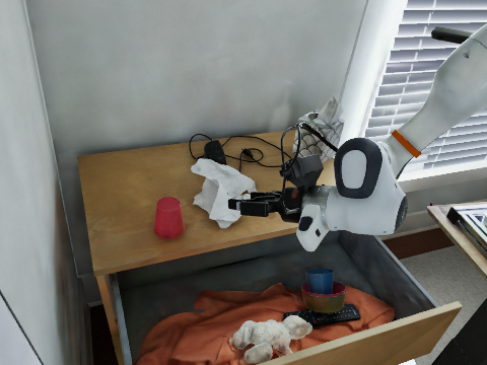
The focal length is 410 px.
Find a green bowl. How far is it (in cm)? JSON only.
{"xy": [314, 302], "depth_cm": 106.5}
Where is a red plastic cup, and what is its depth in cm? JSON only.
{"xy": [171, 226], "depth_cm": 98.2}
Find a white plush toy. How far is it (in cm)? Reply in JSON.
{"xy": [259, 330], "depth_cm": 92.7}
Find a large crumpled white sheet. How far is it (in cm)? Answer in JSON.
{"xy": [216, 175], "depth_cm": 116.3}
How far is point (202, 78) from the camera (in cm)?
128.4
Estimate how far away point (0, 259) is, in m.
0.489
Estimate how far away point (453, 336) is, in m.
1.696
